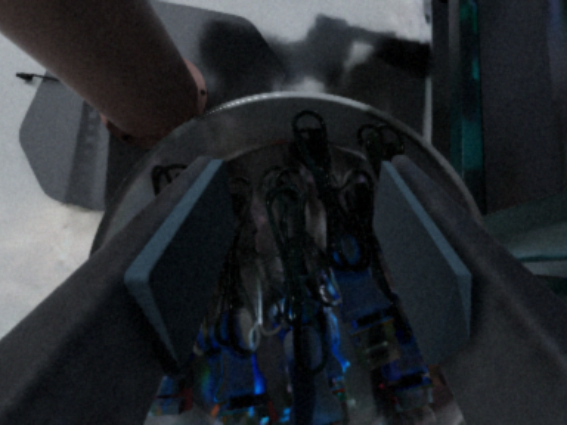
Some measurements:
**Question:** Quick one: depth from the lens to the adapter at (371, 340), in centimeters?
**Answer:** I'd estimate 18.0 cm.

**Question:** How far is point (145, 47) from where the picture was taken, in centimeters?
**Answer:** Estimated at 42.2 cm.

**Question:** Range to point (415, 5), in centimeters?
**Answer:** I'd say 64.4 cm.

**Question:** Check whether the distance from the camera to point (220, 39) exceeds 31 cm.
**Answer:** yes

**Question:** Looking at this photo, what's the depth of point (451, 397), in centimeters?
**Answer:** 19.1 cm.

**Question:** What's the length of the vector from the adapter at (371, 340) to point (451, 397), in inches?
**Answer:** My estimate is 3.1 in.

